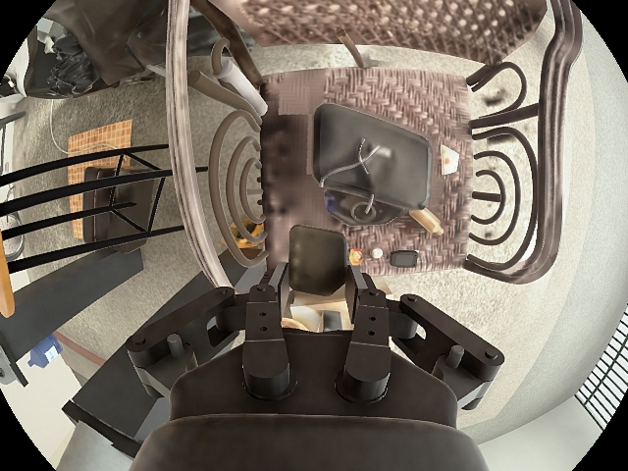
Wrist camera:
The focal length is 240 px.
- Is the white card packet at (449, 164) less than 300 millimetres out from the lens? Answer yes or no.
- no
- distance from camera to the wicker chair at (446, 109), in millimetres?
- 435 millimetres
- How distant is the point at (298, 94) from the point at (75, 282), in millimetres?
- 924 millimetres
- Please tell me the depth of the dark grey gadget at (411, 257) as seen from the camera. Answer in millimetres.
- 505 millimetres
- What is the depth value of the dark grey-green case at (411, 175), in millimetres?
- 399 millimetres
